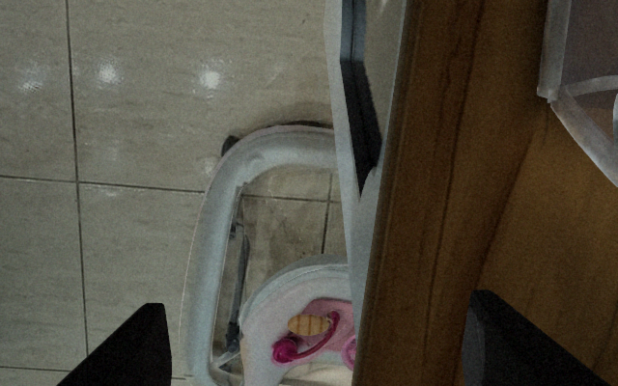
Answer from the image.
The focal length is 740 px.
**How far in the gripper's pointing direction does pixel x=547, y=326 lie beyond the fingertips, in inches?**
I'd say 5.7 inches.

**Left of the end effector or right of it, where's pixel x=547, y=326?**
I'd say right.

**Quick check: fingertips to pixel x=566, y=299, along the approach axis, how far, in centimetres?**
Something like 14.6 centimetres.

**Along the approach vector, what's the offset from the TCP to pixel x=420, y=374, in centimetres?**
Close to 14.3 centimetres.

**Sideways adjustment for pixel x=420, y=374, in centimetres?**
That's 4.8 centimetres to the right.

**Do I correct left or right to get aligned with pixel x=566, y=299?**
From what I can see, right.

